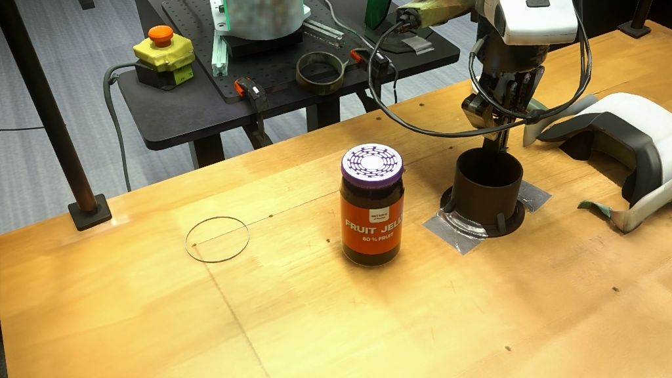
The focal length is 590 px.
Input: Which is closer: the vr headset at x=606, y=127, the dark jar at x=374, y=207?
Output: the dark jar
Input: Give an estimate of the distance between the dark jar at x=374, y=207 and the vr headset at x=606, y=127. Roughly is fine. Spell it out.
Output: thirty-six centimetres
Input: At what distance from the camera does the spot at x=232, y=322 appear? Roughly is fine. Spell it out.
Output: sixty-three centimetres
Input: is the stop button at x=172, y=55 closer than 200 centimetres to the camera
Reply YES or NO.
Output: YES
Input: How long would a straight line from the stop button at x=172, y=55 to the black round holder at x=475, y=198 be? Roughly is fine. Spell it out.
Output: fifty-nine centimetres
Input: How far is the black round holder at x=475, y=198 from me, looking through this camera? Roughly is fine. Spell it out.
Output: seventy centimetres
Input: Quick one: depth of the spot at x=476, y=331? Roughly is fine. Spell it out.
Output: sixty-one centimetres
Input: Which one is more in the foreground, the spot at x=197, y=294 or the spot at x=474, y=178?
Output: the spot at x=197, y=294
